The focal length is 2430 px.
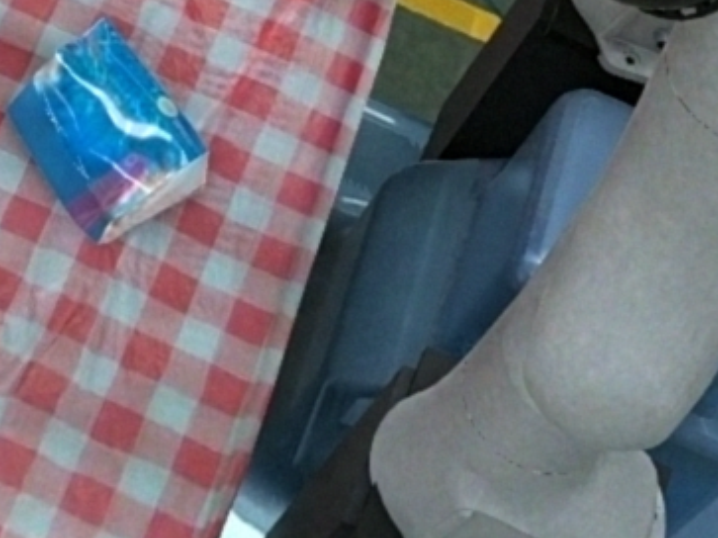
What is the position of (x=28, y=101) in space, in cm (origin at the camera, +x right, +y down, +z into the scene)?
(-24.2, -12.3, 177.3)

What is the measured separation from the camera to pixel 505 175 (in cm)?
203.9

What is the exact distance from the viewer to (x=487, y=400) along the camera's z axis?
161.6 centimetres

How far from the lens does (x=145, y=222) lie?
1795 mm

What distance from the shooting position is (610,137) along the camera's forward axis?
6.371 feet

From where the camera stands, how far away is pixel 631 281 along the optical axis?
140.4 cm

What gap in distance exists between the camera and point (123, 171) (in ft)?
5.734

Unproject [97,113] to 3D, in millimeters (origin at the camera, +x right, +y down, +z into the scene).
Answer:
(-189, -112, 1756)

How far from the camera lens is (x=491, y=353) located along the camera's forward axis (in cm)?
160.7

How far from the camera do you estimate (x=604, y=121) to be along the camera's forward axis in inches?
76.67

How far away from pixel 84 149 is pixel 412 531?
359 millimetres

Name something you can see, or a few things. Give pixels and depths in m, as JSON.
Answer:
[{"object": "blue plastic pack", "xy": [78, 141], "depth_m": 1.757}]
